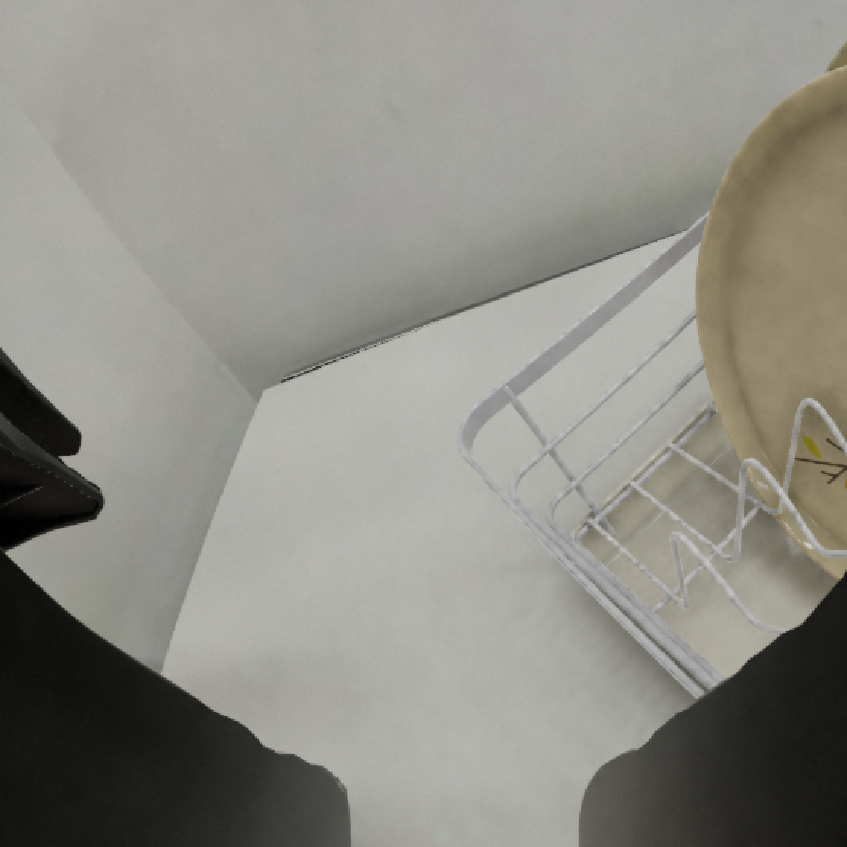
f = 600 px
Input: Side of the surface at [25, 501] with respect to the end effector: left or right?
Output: left
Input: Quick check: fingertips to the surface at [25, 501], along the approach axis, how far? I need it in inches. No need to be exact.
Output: approximately 5 in
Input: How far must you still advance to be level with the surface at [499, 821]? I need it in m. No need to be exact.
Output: approximately 0.20 m
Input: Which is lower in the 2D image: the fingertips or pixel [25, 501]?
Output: the fingertips
